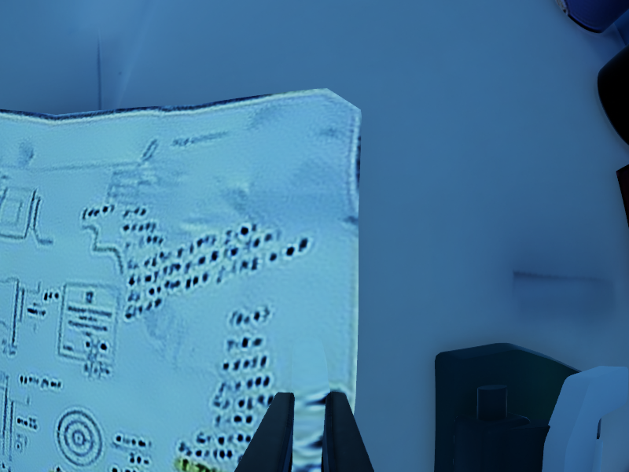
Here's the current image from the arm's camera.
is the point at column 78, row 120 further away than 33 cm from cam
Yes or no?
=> No.
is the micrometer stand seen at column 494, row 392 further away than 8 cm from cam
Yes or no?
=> Yes.
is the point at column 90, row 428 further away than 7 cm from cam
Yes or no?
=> Yes.
